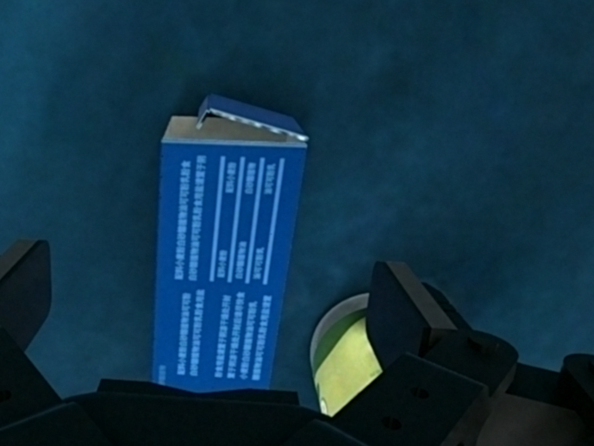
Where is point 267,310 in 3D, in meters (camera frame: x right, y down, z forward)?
(-0.013, 0.034, 0.216)

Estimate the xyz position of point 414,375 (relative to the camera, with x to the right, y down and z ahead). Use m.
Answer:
(0.016, 0.022, 0.084)

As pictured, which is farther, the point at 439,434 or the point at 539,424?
the point at 539,424

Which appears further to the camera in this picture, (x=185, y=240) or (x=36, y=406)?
(x=185, y=240)

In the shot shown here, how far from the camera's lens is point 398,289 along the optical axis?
0.13m

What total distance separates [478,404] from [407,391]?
1.1 centimetres

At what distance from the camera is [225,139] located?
234mm

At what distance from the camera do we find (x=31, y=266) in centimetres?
12.3

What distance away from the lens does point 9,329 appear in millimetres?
111

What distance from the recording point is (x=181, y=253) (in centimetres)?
20.3

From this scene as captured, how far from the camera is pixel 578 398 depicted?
98 mm

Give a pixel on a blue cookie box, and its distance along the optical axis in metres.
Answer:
(213, 235), 0.202 metres

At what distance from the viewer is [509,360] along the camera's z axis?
0.10m

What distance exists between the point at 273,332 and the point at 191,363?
36 millimetres

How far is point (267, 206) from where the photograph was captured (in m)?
0.20

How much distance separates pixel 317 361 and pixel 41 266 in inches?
5.96

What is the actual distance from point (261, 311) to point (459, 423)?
5.70 inches
